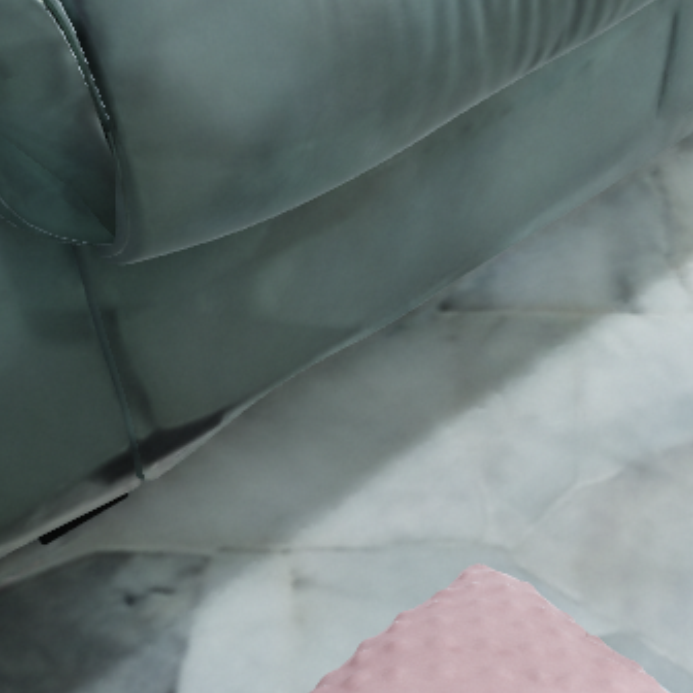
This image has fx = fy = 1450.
point (x=347, y=279) camera range - 115.2 cm
depth of point (x=609, y=108) - 124.7 cm
point (x=378, y=54) z distance from camera - 90.8 cm
sensor-to-point (x=328, y=172) distance - 93.5 cm
point (x=605, y=448) depth estimate - 117.7 cm
distance from camera to point (x=623, y=628) - 106.7 cm
point (x=328, y=172) → point (x=347, y=279) length - 22.5 cm
